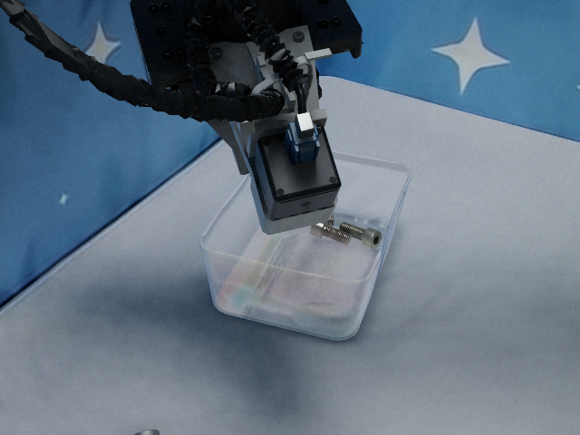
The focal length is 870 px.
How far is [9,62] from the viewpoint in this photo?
0.483 metres

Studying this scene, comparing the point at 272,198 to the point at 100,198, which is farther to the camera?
the point at 100,198

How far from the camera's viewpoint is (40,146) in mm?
533

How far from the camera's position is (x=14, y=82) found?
1.615ft

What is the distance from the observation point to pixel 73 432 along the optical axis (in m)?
0.446

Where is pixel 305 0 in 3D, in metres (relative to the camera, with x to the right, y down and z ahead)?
(0.008, -0.106, 0.428)

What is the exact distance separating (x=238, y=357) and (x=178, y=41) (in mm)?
186

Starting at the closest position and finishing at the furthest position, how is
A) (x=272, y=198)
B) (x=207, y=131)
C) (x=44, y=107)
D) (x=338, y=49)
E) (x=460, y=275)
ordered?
(x=272, y=198)
(x=338, y=49)
(x=44, y=107)
(x=460, y=275)
(x=207, y=131)

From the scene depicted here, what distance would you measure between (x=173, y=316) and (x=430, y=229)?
0.645ft

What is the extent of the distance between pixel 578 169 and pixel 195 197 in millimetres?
303

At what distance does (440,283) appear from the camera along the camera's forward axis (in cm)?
56.3

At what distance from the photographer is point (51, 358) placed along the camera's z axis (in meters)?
0.490

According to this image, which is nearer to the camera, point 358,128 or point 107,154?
point 107,154

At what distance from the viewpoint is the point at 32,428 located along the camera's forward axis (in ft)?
1.469

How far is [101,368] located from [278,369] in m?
0.098

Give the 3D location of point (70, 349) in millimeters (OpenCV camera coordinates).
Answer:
(-125, 75, 497)

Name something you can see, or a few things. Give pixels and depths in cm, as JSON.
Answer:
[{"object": "silver bolt", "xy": [372, 235], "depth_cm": 57.7}, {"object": "short bolt", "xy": [314, 229], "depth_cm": 58.6}]

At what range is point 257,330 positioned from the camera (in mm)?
517
